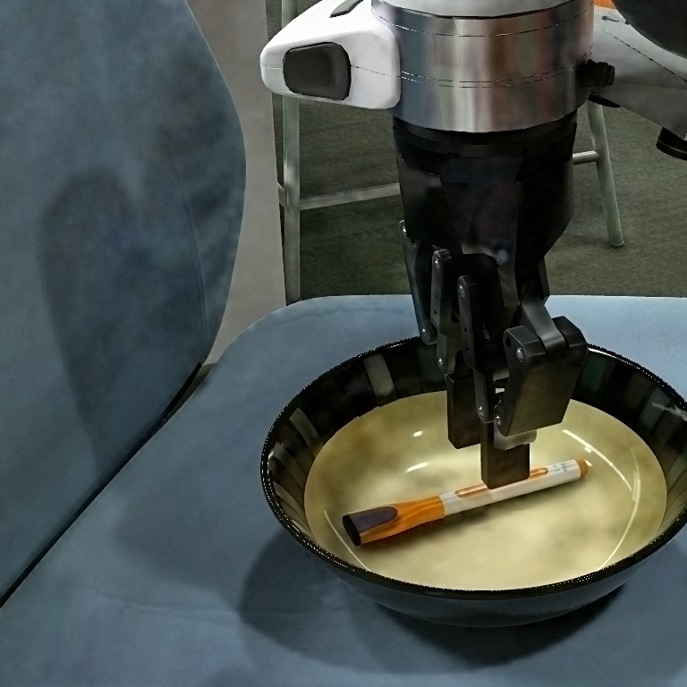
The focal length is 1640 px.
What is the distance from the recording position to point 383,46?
631 millimetres

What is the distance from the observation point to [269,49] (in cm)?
66.1

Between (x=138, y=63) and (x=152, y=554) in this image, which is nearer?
(x=152, y=554)

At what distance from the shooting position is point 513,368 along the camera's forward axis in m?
0.670

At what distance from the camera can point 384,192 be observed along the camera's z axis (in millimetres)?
2190

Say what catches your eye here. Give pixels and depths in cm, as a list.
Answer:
- stool (291, 104): 209.8 cm

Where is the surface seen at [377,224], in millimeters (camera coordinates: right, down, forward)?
(51, -175, 2419)

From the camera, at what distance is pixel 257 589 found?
0.751 metres

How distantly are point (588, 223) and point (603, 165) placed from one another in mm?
151

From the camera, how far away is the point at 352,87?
0.651 meters

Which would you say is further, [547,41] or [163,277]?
[163,277]

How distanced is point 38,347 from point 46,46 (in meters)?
0.149

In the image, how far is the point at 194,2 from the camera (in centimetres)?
167.6

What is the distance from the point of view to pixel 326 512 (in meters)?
0.765

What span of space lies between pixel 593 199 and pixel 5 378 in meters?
1.792

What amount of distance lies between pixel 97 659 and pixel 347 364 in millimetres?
191

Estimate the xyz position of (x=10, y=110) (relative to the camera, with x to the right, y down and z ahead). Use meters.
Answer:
(-0.159, -0.111, 0.783)

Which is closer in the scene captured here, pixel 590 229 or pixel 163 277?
pixel 163 277
